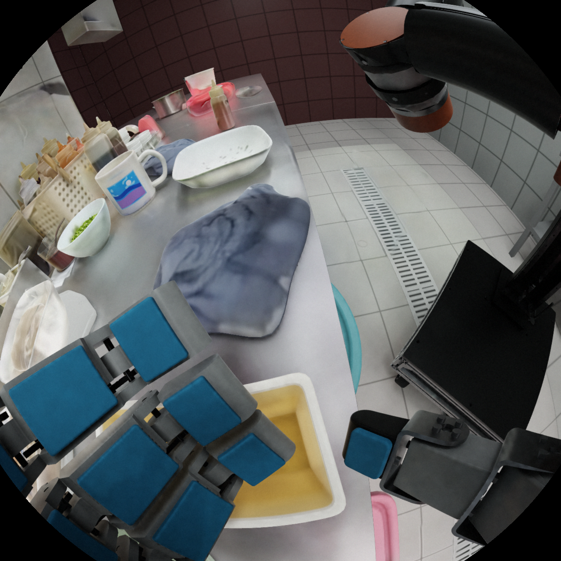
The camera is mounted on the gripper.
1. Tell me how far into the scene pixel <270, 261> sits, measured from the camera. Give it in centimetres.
18.8 centimetres
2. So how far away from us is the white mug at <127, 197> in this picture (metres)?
0.299 metres
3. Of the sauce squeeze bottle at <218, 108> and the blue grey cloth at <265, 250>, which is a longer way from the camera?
the sauce squeeze bottle
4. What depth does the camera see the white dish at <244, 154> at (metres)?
0.350 metres
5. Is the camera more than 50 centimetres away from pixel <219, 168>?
no
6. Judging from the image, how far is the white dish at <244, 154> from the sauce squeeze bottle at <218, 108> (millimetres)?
214 millimetres
